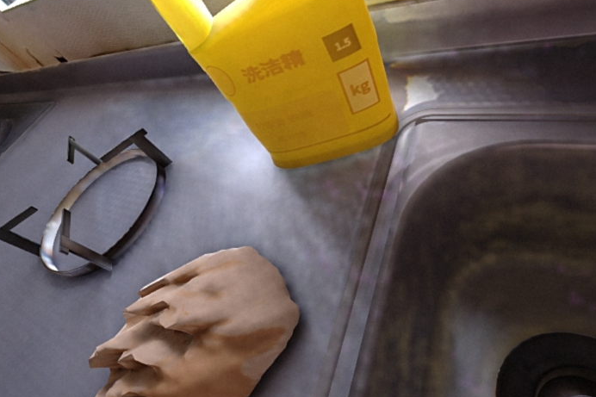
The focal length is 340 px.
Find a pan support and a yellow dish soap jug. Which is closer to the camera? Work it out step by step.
Pan support: pixel (114, 251), depth ≈ 38.5 cm
Yellow dish soap jug: pixel (287, 68), depth ≈ 26.6 cm
Compare the depths: 26.6 < 38.5
Answer: yellow dish soap jug
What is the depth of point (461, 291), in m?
0.402
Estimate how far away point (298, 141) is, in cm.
32.9
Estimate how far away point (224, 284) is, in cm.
26.4
